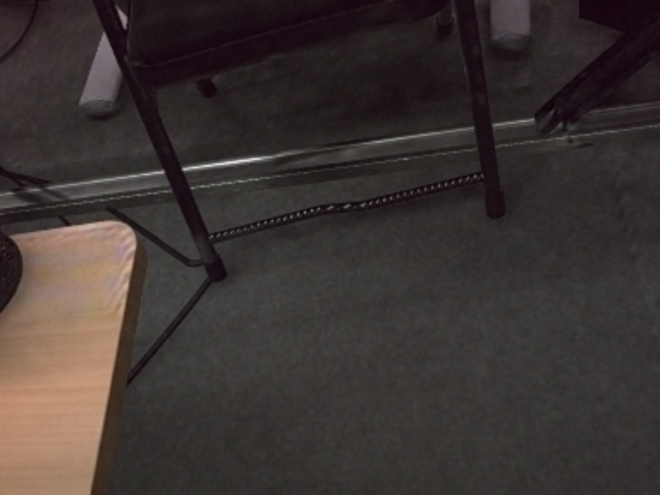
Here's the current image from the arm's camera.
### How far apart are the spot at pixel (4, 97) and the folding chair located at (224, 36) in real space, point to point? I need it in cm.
88.2 centimetres

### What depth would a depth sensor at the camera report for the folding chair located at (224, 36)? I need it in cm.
97.7 centimetres

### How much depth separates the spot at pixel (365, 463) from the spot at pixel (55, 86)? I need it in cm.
61.0 centimetres

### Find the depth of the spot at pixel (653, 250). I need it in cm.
114.6 centimetres

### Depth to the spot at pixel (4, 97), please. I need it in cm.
169.3 centimetres

